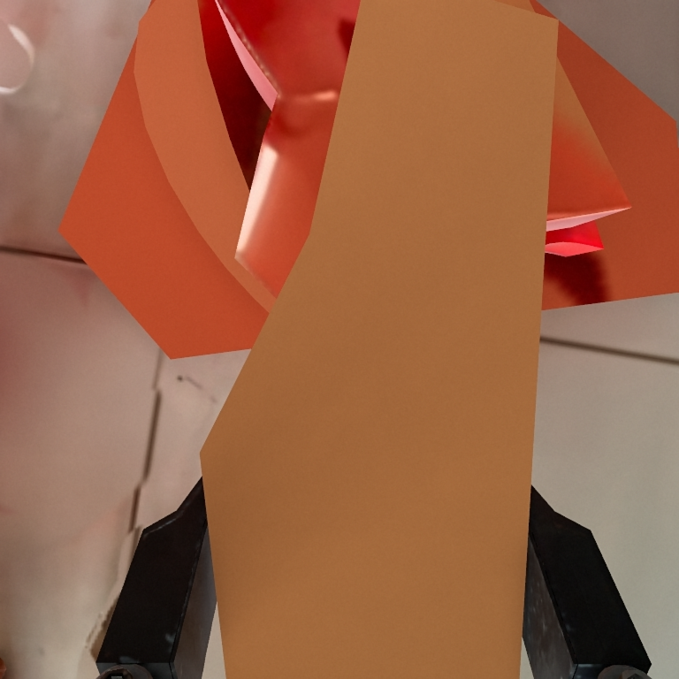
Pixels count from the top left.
The estimated distance from the angular block @ <443, 124> to pixel <219, 326> is 235 millimeters.
Looking through the camera, the angular block @ <443, 124> is about 108 millimeters away.
The Euclidean distance from pixel <101, 142> to pixel <237, 413> measures 263 millimeters.
In camera coordinates, pixel <455, 637> has a depth of 113 millimeters.
